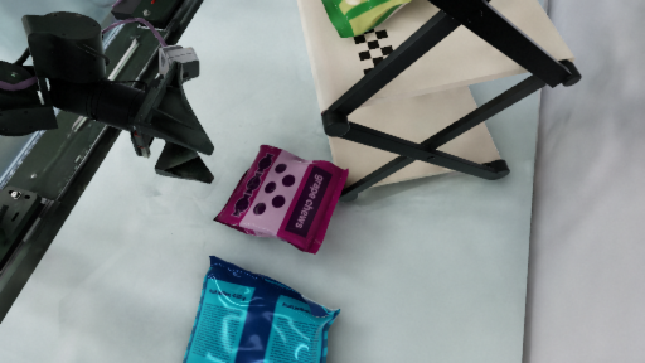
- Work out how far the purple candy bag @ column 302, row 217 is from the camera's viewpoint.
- 0.473 m
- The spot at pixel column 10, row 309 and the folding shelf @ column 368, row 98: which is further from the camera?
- the spot at pixel column 10, row 309
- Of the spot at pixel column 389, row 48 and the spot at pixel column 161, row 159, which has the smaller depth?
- the spot at pixel column 389, row 48
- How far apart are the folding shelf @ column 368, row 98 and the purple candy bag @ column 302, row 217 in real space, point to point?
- 0.202 m
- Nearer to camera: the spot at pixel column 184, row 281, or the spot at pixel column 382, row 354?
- the spot at pixel column 382, row 354
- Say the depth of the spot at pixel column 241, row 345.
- 0.435 m
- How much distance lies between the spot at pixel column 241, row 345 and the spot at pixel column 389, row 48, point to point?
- 0.388 m
